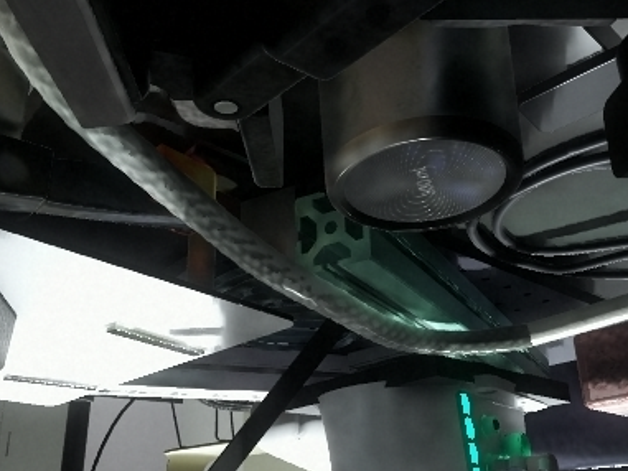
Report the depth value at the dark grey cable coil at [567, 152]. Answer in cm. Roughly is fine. 27 centimeters
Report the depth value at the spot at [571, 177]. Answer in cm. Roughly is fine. 30 centimeters
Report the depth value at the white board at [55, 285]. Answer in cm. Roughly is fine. 27 centimeters
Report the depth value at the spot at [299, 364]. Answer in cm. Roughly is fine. 31 centimeters
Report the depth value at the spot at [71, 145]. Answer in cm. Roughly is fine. 28 centimeters
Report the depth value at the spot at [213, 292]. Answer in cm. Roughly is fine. 28 centimeters
